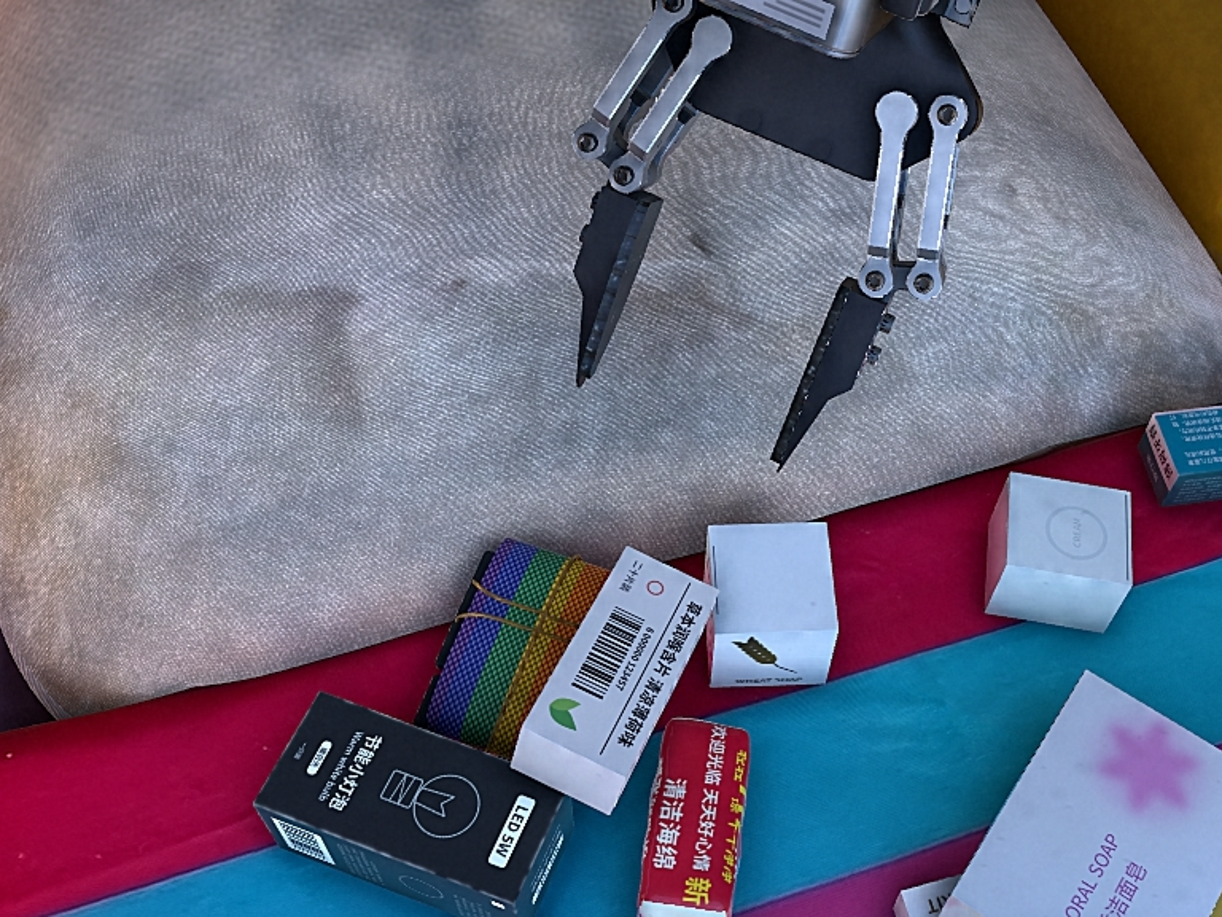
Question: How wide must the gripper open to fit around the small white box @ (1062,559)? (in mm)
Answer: around 54 millimetres

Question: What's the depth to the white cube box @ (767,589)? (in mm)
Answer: around 468 millimetres

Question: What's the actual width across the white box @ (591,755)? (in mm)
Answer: around 34 millimetres

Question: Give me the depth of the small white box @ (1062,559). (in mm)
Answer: around 492 millimetres

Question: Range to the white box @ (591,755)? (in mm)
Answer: around 408 millimetres

